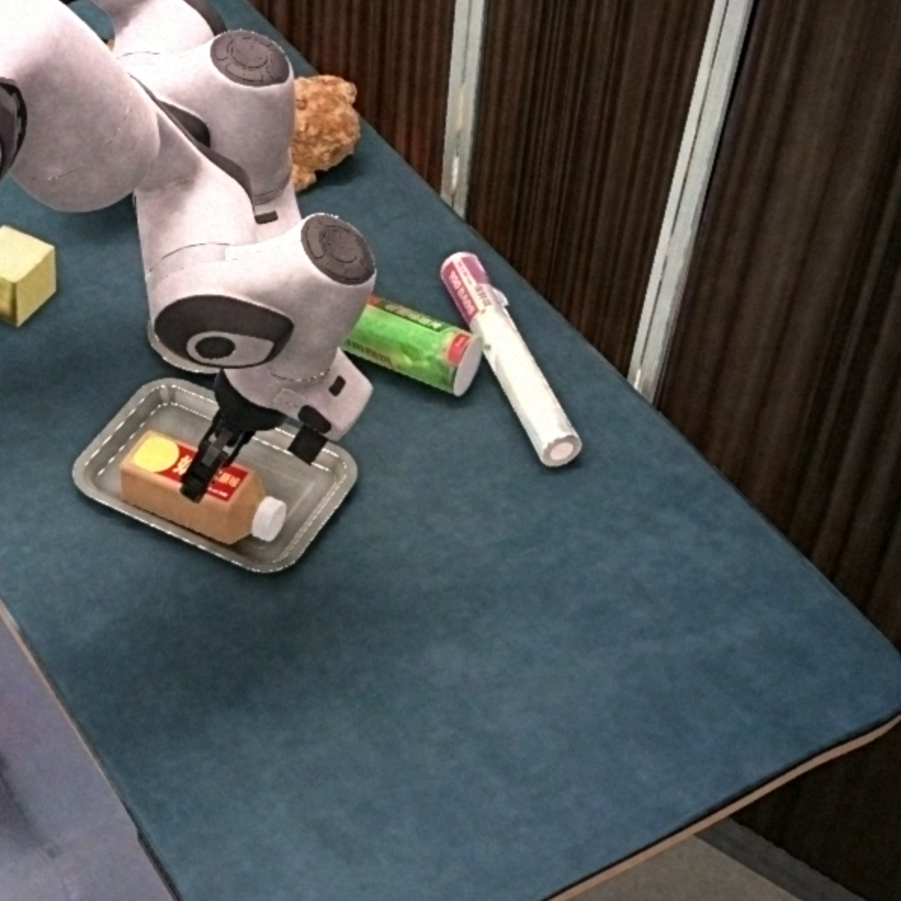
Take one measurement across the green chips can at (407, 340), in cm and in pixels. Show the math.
Physical size: about 6.4 cm
Edge pixels: (396, 371), (419, 313)
Apparent size = sqrt((419 - 396)^2 + (371 - 313)^2) = 62 px
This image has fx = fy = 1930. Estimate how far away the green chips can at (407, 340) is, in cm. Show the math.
Distance = focal length * physical size / apparent size = 1930 * 6.4 / 62 = 199.2 cm
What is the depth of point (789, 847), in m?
2.348
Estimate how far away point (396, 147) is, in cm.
250.2
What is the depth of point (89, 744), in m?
1.677
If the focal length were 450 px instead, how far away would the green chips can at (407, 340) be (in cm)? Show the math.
Distance = focal length * physical size / apparent size = 450 * 6.4 / 62 = 46.5 cm
